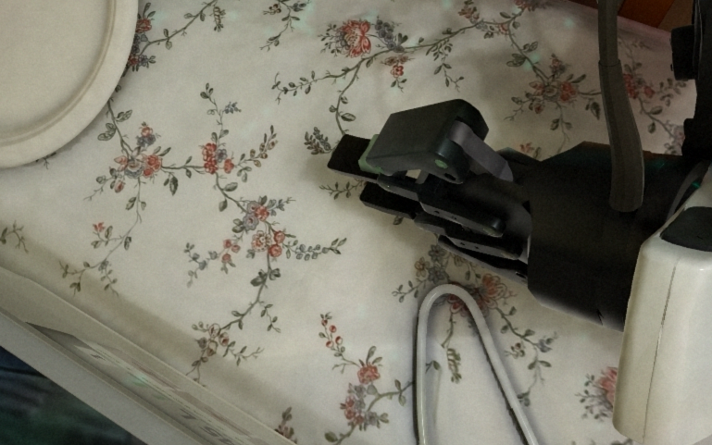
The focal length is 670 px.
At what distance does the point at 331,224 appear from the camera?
504 mm

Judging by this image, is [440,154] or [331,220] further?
[331,220]

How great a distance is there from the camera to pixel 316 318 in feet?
1.596

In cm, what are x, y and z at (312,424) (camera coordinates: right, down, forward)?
(-3.1, 14.2, 47.2)

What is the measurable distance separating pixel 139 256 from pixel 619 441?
368 millimetres

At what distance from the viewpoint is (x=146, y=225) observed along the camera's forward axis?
517 mm

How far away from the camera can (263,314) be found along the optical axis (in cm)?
49.2

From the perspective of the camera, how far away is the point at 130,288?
510mm

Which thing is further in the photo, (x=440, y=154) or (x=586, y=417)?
(x=586, y=417)

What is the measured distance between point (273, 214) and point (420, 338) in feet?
0.476

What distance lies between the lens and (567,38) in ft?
1.739

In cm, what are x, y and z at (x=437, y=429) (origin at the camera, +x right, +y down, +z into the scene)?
(5.7, 14.6, 47.0)

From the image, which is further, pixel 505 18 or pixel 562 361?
pixel 505 18

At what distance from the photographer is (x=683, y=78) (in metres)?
0.268

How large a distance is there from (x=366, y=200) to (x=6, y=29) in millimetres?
342

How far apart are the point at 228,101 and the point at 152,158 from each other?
0.246 feet

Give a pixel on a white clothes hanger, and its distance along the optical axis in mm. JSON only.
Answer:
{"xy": [517, 409], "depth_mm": 454}

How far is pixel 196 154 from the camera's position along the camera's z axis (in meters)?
0.526
